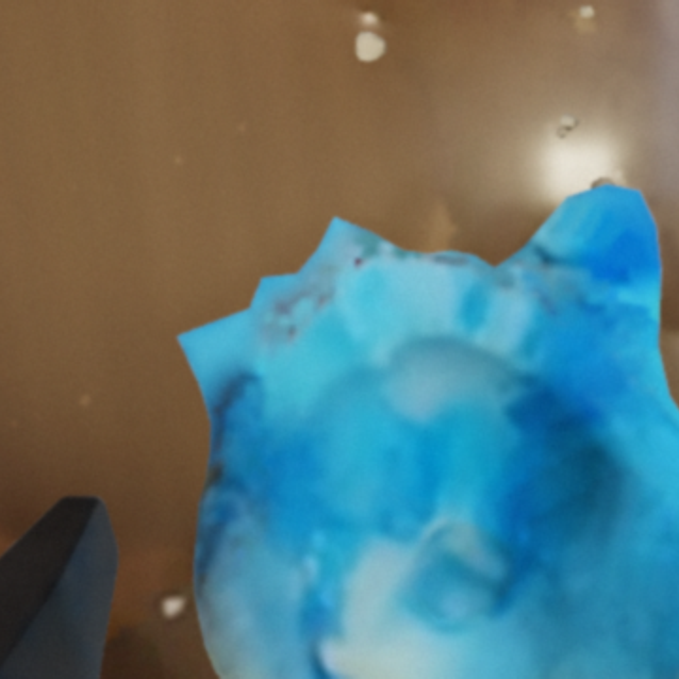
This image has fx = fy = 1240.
Q: Fingertips to the spot at 268,347, what's the distance? I need it in mm. Number only.
A: 28
